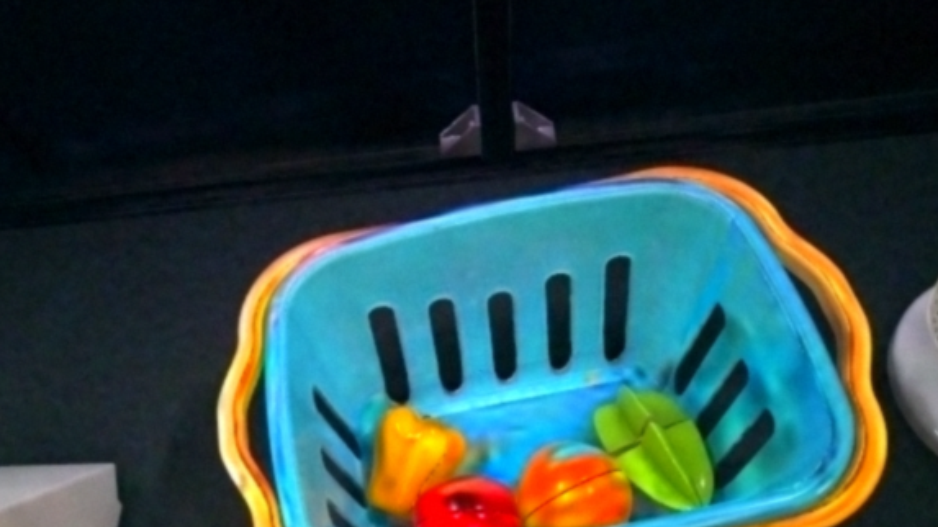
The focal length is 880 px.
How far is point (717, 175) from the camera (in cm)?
43.1
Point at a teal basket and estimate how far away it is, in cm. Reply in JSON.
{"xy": [297, 323], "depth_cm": 43.5}
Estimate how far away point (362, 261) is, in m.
0.44
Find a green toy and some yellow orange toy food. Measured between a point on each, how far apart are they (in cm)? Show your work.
Green toy: at (652, 467), depth ≈ 45.7 cm
Yellow orange toy food: at (400, 467), depth ≈ 46.8 cm
Gap across the image ≈ 13.1 cm
Depth gap = 46.8 - 45.7 = 1.1 cm
Total distance = √(gap across the image² + depth gap²) = √(13.1² + 1.1²) = 13.1 cm
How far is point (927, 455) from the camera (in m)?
0.47
